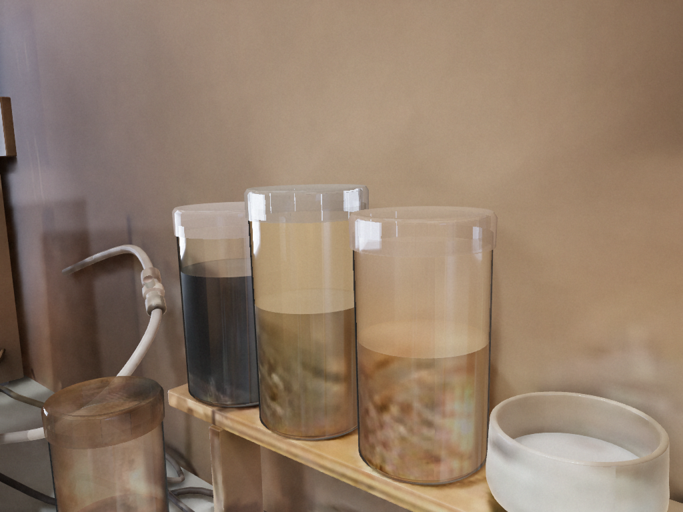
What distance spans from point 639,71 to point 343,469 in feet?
0.918

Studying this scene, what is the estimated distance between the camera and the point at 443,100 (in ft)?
1.275

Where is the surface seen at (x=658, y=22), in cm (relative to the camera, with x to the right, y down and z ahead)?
(15.8, -11.7, 30.0)

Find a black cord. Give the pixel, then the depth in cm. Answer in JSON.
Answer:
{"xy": [5, 479], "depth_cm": 59.3}

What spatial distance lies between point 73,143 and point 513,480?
68.4cm

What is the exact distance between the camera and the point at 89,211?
75.6 cm

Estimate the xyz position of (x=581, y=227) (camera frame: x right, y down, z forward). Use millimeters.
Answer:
(136, -16, 339)

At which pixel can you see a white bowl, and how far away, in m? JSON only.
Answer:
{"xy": [545, 485], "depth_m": 0.268}

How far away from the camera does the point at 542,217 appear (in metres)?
0.354

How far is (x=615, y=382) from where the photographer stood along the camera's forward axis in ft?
1.110

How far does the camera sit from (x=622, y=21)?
31.1 centimetres

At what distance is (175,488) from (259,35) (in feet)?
1.537

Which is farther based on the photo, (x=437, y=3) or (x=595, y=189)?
(x=437, y=3)

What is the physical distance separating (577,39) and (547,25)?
0.064ft

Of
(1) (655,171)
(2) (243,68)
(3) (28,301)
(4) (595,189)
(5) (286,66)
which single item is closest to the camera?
(1) (655,171)

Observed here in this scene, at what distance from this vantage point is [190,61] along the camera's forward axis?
22.39 inches

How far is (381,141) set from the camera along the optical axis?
428mm

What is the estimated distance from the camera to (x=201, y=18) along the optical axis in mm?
549

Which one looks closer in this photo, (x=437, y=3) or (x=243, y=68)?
(x=437, y=3)
